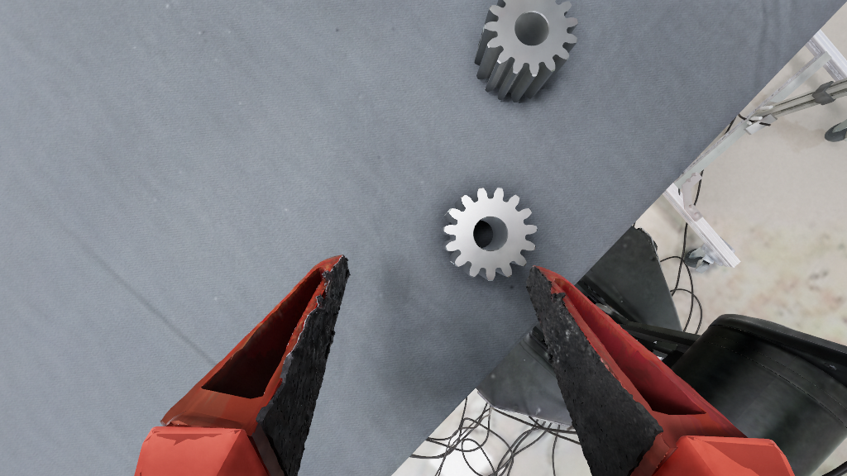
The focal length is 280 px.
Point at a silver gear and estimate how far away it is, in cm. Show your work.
Pixel: (516, 231)
Endpoints: (456, 200), (521, 266)
Span in pixels = √((521 − 456)² + (266 − 200)²) = 93 px
True span ≈ 4.3 cm
Depth = focal length × true span ÷ span in pixels = 280 × 4.3 ÷ 93 = 12.9 cm
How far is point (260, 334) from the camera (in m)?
0.064
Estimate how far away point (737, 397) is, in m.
0.286
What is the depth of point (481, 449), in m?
1.003
